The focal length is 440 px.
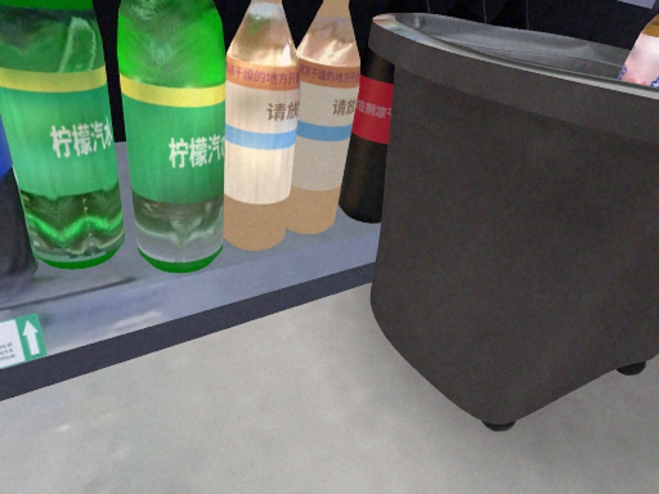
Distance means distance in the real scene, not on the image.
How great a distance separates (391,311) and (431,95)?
0.257 meters

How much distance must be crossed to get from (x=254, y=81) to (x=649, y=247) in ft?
1.214

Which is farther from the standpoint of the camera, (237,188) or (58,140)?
(237,188)

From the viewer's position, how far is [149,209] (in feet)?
1.423

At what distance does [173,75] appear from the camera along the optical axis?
365 millimetres

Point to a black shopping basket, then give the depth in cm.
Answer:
(500,188), 35.2 cm

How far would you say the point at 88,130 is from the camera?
39.6 cm

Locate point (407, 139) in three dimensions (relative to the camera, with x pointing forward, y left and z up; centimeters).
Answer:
(44.1, -7.9, 10.9)

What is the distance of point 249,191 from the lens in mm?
491

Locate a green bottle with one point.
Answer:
(171, 79)

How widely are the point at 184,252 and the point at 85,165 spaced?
0.124 m

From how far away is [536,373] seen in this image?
41.4cm

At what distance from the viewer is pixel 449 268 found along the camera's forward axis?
0.423 meters

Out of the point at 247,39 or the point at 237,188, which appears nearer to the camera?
the point at 247,39

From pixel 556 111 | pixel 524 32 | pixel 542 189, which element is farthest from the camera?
pixel 524 32

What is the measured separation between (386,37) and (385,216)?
8.21 inches

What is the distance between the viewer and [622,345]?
0.490 metres

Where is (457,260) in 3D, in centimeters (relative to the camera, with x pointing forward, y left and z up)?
(41.2, -12.1, -1.3)

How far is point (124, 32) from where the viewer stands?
35.9 centimetres
